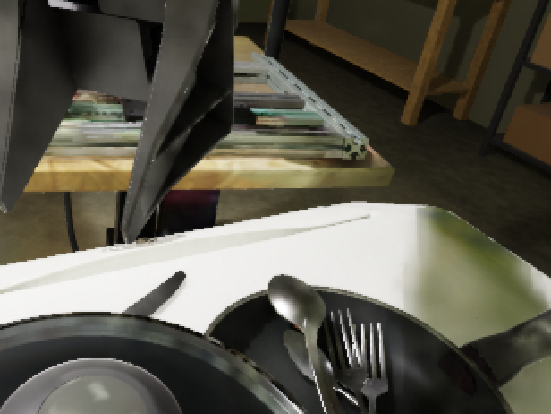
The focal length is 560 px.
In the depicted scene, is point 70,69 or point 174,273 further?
point 174,273

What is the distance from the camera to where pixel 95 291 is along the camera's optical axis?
0.441 meters

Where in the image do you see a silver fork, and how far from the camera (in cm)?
(347,380), 40.5 cm

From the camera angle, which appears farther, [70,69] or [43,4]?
[70,69]

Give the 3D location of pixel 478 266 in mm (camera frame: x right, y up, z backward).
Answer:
(197, -56, -588)

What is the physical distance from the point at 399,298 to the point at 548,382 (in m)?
0.124

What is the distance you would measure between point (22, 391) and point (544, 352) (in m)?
0.372

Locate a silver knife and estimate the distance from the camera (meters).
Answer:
(136, 309), 0.429 meters

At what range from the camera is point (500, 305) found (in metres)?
0.538

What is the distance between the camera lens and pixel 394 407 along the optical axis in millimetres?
405

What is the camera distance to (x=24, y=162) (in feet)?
0.758

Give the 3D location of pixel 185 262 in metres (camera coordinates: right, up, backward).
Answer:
(-0.085, -0.049, -0.502)

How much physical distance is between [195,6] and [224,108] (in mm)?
66

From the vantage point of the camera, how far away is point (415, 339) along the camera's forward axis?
43.6cm

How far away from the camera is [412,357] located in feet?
1.425

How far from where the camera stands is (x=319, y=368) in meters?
0.388

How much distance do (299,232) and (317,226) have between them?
2.2cm

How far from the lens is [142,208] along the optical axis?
0.221 metres

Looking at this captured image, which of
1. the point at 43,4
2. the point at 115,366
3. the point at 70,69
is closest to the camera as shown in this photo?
the point at 115,366
